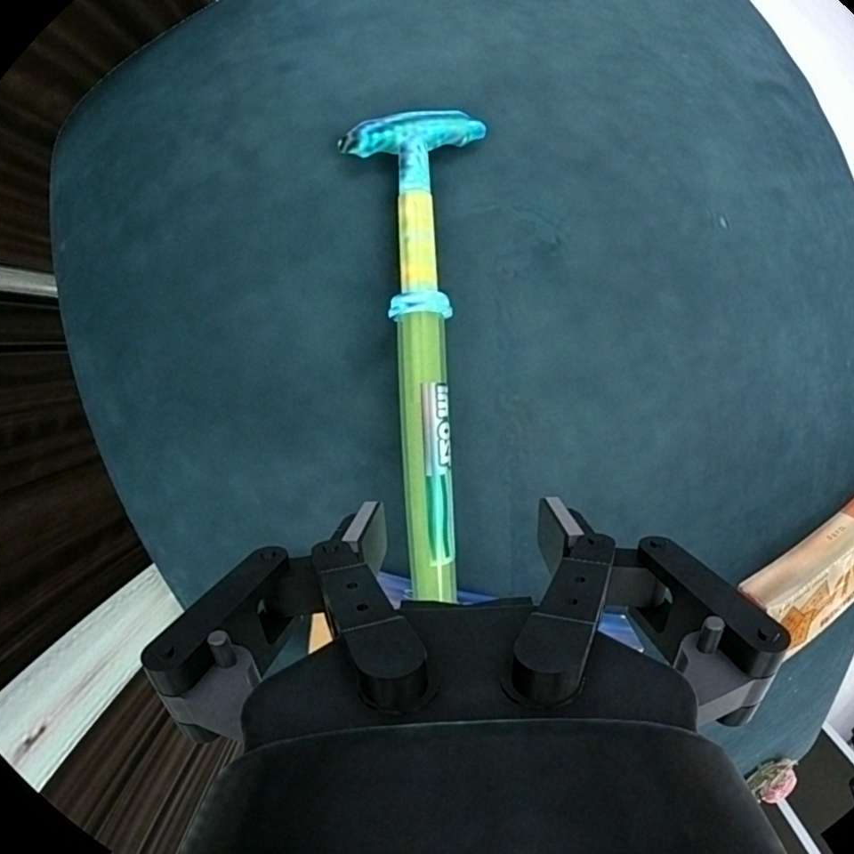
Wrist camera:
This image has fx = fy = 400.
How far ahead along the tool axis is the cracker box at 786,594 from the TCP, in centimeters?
About 4.0 centimetres
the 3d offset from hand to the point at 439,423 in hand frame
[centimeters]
Left by 1.0 centimetres, up by 3.5 centimetres, forward by 2.8 centimetres
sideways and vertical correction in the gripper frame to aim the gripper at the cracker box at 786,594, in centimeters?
Right by 25.6 centimetres, down by 10.2 centimetres
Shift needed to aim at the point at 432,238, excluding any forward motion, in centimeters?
Left by 1.3 centimetres, up by 12.3 centimetres
